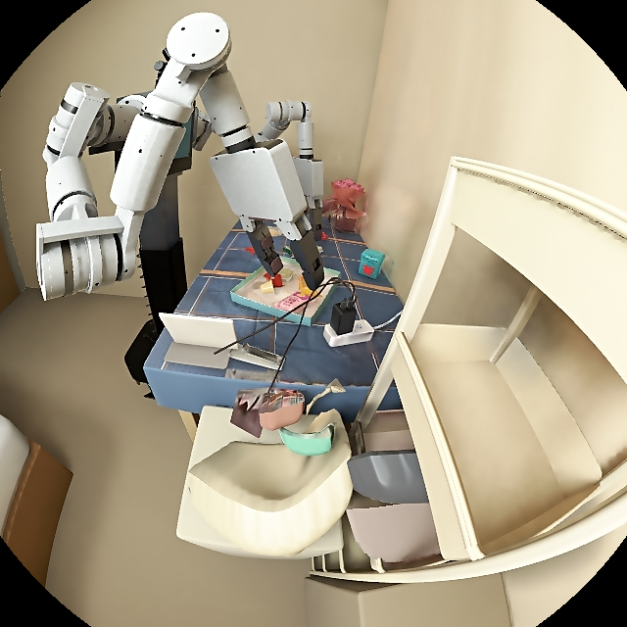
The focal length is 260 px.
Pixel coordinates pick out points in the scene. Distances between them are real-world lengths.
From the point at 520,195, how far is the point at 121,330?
80.44 inches

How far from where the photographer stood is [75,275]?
0.799 ft

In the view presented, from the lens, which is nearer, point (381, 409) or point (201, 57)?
point (201, 57)

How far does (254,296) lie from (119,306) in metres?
1.706

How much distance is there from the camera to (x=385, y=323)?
2.280ft

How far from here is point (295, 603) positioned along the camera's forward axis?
0.532m

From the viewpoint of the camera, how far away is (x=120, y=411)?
1051 millimetres

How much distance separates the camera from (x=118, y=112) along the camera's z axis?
371mm

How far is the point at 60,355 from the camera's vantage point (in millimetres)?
1198

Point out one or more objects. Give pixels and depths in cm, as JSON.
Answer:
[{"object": "teal decorated box", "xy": [369, 258], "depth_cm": 89.1}, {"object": "black charger block", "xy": [343, 318], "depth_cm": 56.8}, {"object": "white power strip", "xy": [362, 331], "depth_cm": 62.2}, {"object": "mint-green curved container", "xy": [302, 445], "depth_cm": 35.3}, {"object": "white rectangular screen", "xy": [192, 347], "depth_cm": 52.9}, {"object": "pink bouquet", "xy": [340, 188], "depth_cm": 119.8}]

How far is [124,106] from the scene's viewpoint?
1.309 feet

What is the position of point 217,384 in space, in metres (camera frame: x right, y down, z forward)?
(-0.192, 0.142, 0.492)

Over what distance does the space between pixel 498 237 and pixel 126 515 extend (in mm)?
1360

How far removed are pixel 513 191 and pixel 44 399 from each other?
1.982m

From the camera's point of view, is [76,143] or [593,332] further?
[76,143]

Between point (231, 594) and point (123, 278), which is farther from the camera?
point (231, 594)

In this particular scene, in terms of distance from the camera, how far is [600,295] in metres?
0.077

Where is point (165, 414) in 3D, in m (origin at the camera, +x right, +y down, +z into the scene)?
(-0.744, 0.508, 1.117)
